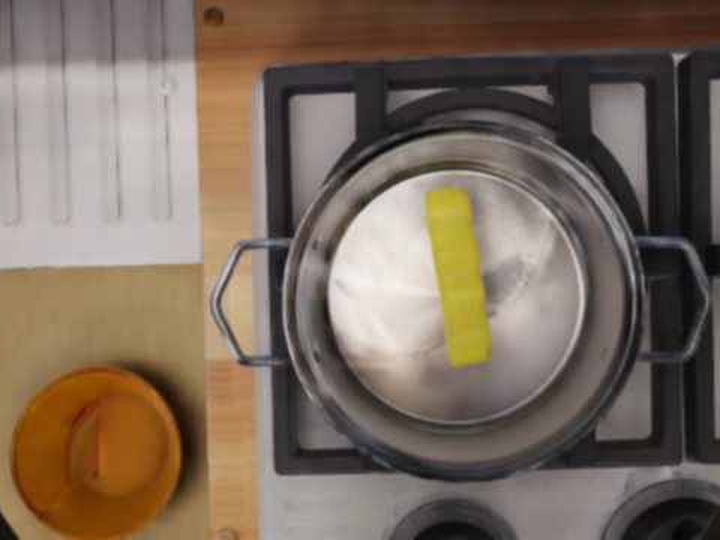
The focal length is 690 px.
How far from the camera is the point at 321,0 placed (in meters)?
0.248

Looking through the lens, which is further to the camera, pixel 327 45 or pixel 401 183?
pixel 327 45

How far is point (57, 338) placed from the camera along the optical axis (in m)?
0.352

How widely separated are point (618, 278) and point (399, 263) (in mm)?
65

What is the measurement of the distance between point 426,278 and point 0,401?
25.3cm

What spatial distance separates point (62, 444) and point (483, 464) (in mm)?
241

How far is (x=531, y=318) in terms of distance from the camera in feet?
0.695

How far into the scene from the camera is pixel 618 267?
0.189 m

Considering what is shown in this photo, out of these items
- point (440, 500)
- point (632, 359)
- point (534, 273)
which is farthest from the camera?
point (440, 500)

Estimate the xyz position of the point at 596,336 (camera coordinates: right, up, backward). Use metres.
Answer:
(0.071, -0.020, -0.203)

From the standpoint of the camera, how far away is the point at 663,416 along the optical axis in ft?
0.725

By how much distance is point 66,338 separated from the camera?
0.352 m

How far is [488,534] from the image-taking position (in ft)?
0.758

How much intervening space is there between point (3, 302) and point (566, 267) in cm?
28.3

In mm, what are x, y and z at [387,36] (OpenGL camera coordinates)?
(10, 84, -247)

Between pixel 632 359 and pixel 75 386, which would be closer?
pixel 632 359

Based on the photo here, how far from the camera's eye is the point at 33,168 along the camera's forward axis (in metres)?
0.255
